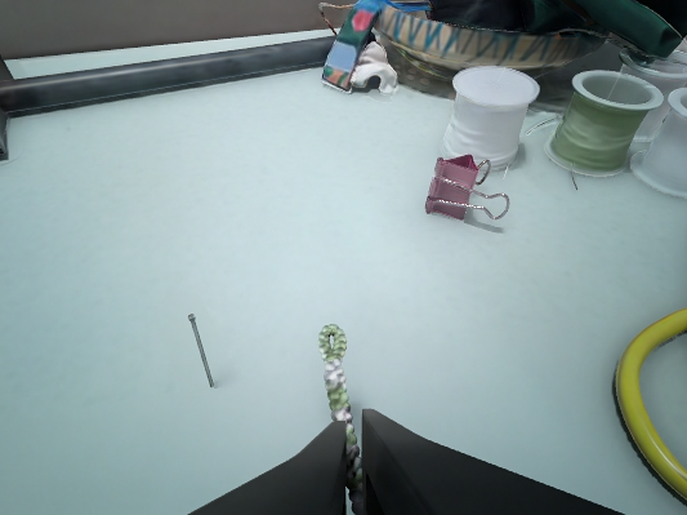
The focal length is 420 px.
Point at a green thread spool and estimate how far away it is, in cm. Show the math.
Position in the image: (592, 119)
Edge pixels: (571, 171), (627, 73)
Size in pixels = sqrt((627 - 571)^2 + (171 - 73)^2) = 113 px
Physical size ≈ 6.7 cm
Distance = focal length * physical size / size in pixels = 420 * 6.7 / 113 = 24.9 cm
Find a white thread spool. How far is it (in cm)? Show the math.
Position in the image: (480, 92)
Edge pixels: (453, 105), (521, 128)
Size in pixels = sqrt((521 - 453)^2 + (128 - 105)^2) = 72 px
Physical size ≈ 4.2 cm
Distance = focal length * physical size / size in pixels = 420 * 4.2 / 72 = 24.5 cm
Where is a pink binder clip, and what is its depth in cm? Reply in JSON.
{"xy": [444, 198], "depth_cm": 22.8}
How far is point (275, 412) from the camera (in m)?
0.16
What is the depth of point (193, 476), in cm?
14.4
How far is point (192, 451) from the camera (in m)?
0.15
